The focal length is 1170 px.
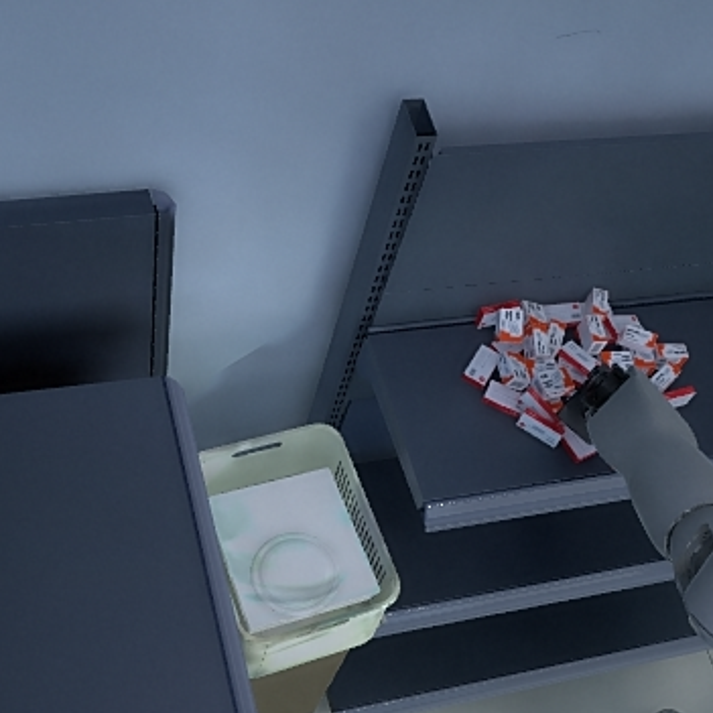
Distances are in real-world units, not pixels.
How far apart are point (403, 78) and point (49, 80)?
0.444 metres

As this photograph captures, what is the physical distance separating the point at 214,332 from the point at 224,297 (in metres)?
0.094

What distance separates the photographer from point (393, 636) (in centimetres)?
239.1

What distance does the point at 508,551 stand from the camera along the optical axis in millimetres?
2133

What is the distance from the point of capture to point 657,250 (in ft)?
6.062

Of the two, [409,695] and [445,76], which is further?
[409,695]

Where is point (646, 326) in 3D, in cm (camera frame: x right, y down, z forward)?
(48.0, -4.9, 193.0)

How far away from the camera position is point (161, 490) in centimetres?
145.7

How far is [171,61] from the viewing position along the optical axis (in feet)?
4.628

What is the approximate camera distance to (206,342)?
6.336 ft

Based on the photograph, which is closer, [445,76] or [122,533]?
[122,533]

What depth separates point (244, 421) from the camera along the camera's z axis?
2.190m

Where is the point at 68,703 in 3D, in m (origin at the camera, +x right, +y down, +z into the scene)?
(-0.324, 0.390, 1.287)

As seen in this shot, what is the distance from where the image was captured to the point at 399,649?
93.66 inches

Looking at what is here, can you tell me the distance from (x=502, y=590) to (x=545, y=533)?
15.3cm

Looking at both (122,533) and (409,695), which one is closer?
(122,533)

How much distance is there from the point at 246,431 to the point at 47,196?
0.789m
